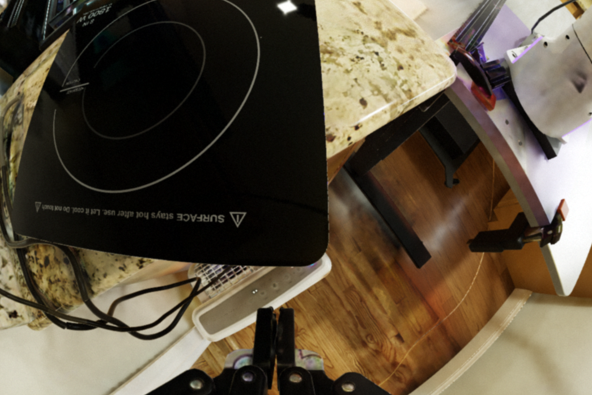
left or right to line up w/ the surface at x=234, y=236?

With respect to the fingers, the surface at x=234, y=236 is located on the left.

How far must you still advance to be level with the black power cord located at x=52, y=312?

The approach-axis offset between the TCP and the black power cord located at x=52, y=312 is 28 mm.

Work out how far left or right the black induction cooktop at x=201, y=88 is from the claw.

Laterally, the black induction cooktop lies away from the gripper tips by 56 mm to the left.

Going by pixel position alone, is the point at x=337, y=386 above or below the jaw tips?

In the camera image, the point at x=337, y=386 is below the jaw tips.

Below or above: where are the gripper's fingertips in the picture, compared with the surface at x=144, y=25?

In the picture, the gripper's fingertips are below the surface at x=144, y=25.

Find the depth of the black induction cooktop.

The black induction cooktop has a depth from the camera of 168 mm.

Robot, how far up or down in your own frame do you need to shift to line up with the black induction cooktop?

The vertical component of the black induction cooktop's offset from the gripper axis, in the wrist image, is 122 mm up.

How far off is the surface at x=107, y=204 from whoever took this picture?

In this image, the depth of the surface at x=107, y=204 is roughly 150 mm.

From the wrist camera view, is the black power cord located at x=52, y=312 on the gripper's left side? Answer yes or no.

yes

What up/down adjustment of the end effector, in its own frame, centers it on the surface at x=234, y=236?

For the arm to point straight at the surface at x=234, y=236, its up/down shift in the tool frame is 32 mm up.

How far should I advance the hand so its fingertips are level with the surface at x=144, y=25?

Measured along the approach axis, the fingertips are short of the surface at x=144, y=25 by 119 mm.

